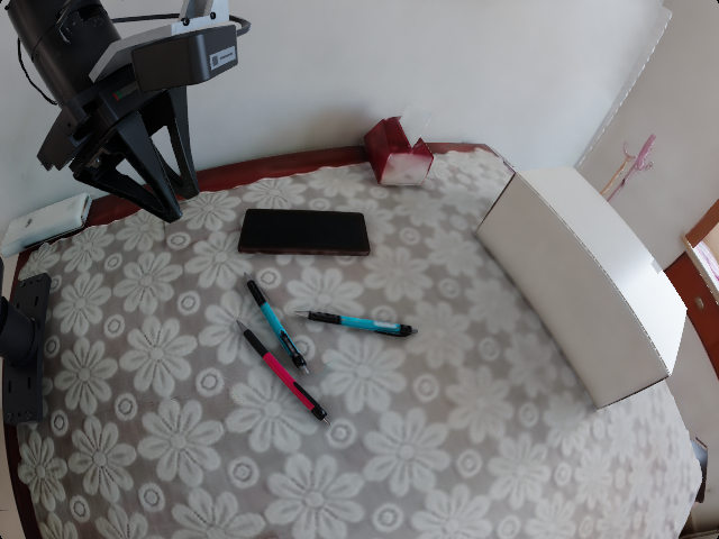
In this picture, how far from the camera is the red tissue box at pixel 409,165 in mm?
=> I'd estimate 466 millimeters.
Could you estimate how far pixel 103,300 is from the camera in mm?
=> Around 287 millimeters.
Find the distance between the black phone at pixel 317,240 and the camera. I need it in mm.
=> About 390 millimeters from the camera.
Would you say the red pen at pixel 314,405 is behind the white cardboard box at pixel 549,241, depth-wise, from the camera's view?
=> no
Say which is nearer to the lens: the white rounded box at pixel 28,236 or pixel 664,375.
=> pixel 664,375
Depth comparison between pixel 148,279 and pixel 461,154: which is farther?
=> Pixel 461,154.
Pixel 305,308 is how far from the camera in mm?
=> Around 340 millimeters.
